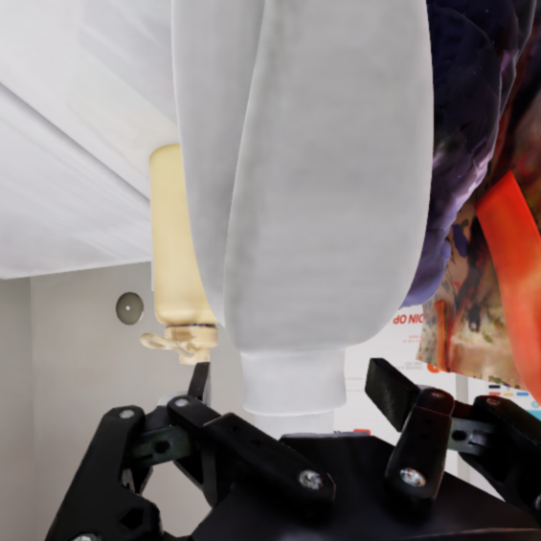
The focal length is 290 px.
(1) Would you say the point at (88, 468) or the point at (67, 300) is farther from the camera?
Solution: The point at (67, 300)
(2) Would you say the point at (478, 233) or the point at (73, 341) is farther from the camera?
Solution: The point at (73, 341)
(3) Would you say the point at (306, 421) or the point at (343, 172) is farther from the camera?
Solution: The point at (306, 421)
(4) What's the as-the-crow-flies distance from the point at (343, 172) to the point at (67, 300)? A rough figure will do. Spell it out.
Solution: Forty-six inches
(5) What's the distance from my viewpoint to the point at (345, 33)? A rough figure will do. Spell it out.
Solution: Three inches
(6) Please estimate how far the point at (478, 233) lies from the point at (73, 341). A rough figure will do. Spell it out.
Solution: Forty-four inches
